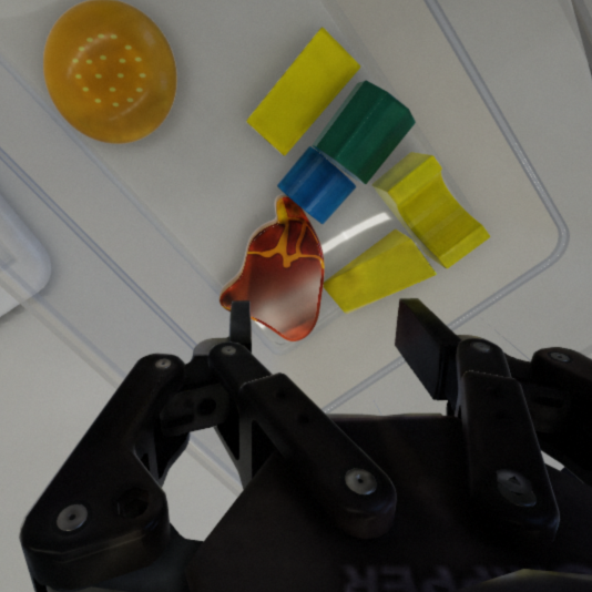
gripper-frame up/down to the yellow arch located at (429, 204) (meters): up: 0.031
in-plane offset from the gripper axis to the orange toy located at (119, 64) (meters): left: 0.094 and up: 0.103
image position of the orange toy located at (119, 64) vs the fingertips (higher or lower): higher
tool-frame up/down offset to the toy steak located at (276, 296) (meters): down: 0.027
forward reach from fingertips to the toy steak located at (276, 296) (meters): 0.082
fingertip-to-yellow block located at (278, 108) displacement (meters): left: 0.012, up: 0.083 and forward: 0.081
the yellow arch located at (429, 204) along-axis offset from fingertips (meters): 0.079
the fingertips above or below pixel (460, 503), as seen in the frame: above
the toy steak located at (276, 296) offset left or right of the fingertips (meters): left: 0.010
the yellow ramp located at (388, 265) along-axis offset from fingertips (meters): 0.077
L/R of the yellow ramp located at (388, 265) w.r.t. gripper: right
